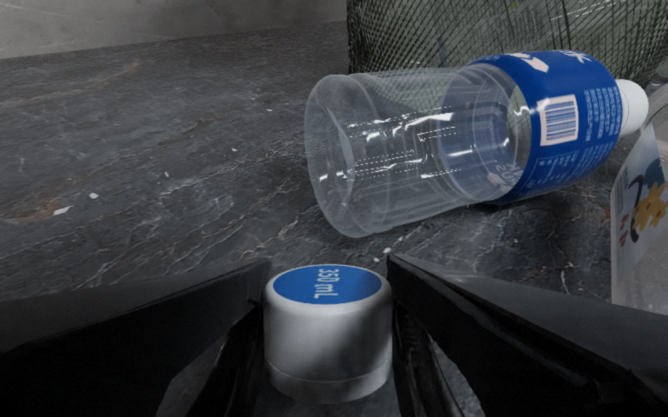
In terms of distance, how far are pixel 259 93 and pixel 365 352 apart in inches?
9.62

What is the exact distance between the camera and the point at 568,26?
0.172 m

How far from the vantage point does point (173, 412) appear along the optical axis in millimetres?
99

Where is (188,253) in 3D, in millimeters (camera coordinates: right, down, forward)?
(-58, 18, 145)

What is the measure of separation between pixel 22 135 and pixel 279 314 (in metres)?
0.235

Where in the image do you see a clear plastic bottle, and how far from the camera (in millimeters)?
[550, 143], 134 millimeters

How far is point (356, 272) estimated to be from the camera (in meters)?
0.091

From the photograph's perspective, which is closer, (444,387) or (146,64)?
(444,387)

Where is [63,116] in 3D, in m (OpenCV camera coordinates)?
(-0.177, -0.060, 0.237)

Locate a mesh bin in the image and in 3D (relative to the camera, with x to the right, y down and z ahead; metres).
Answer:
[357,41], at (0.016, -0.114, 0.248)

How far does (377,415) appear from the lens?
10.0 centimetres

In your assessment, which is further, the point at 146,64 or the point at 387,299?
the point at 146,64

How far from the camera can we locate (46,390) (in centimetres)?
2.4

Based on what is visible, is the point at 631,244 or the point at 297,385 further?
the point at 631,244

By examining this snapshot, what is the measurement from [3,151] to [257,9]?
1.121ft

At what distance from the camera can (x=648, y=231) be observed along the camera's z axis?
11.1cm

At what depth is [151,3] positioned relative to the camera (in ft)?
1.279

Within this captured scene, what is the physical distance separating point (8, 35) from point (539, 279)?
47.2 centimetres

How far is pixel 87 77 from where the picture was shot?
0.963 feet
